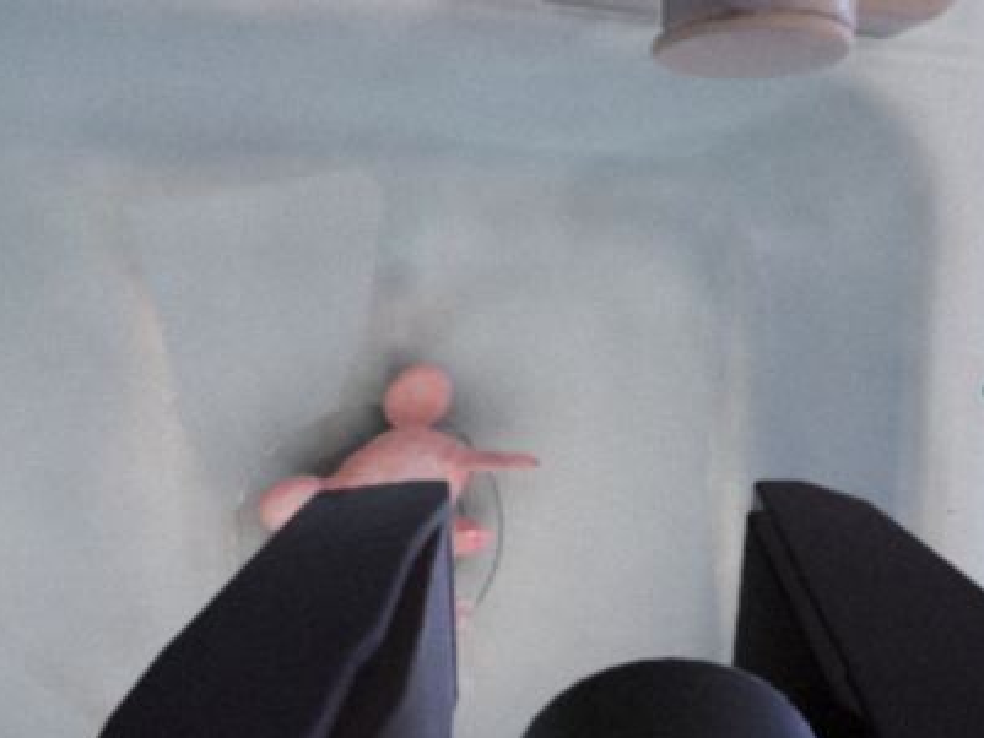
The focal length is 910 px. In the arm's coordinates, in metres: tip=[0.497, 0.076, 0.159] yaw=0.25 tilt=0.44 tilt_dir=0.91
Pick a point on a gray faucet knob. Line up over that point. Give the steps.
Gray faucet knob: at (774, 33)
Going straight down, the gripper lands at: (394, 453)
Offset right in the picture ≈ 0.025 m
Offset up in the picture ≈ 0.060 m
Picture right, in the arm's axes = (cos(yaw), sin(yaw)) = (cos(0.25), sin(0.25)) = (0.969, 0.247)
Picture up, in the arm's axes = (-sin(yaw), cos(yaw)) = (-0.247, 0.969)
Move = offset right × picture right + offset up × picture up = 0.025 × (0.969, 0.247) + 0.060 × (-0.247, 0.969) = (0.009, 0.064) m
Goal = tip + move = (0.497, 0.076) + (0.009, 0.064) = (0.506, 0.140) m
Distance to move = √(0.009² + 0.064²) = 0.065 m
Lined up before moving (within 0.02 m)? 0.065 ≥ 0.02, so no
